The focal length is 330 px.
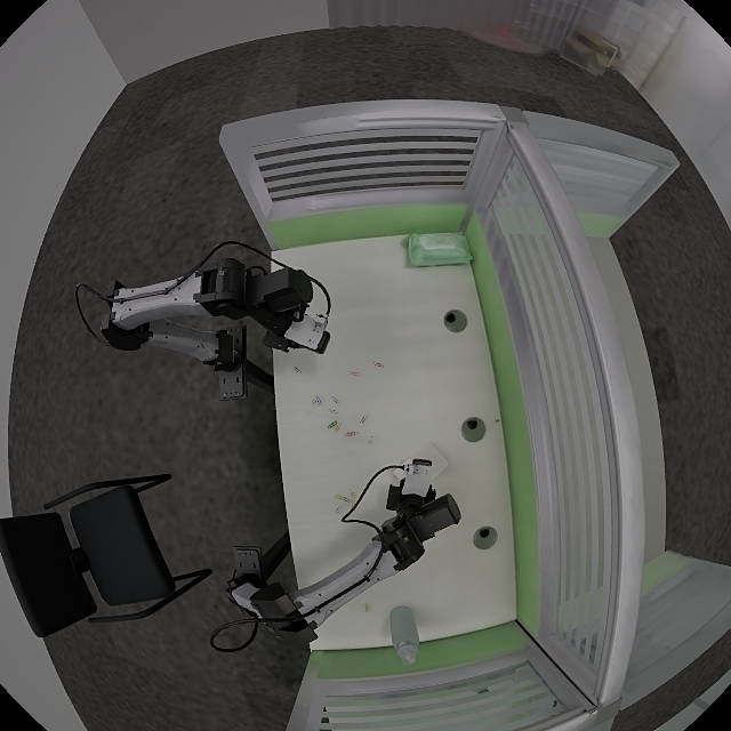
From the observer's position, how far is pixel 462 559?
75.5cm

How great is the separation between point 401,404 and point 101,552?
57.18 inches

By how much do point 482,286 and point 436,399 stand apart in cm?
34.0

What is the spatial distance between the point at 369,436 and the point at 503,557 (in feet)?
1.659

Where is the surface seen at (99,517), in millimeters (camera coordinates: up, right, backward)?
(-659, -1147, -1014)

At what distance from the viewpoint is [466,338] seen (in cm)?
88.7

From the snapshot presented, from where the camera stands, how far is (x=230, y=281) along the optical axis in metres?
0.458

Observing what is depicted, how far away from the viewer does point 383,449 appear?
82.7 cm

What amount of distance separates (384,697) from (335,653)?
0.249 meters

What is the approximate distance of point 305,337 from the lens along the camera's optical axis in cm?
58.2

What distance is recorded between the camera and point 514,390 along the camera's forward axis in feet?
2.465

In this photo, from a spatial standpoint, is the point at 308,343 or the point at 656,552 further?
the point at 656,552

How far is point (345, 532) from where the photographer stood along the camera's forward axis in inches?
30.70

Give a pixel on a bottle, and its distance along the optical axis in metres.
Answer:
(401, 640), 0.567 metres

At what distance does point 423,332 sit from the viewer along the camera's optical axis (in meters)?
0.892

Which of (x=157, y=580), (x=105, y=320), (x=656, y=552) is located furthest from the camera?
(x=157, y=580)

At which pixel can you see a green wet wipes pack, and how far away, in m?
(456, 244), 0.885 m

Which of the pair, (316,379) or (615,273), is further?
(615,273)

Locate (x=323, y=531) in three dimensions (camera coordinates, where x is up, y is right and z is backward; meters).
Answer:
(-0.427, -0.107, -0.781)

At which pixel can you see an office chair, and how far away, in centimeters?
[133, 563], 97.3 centimeters
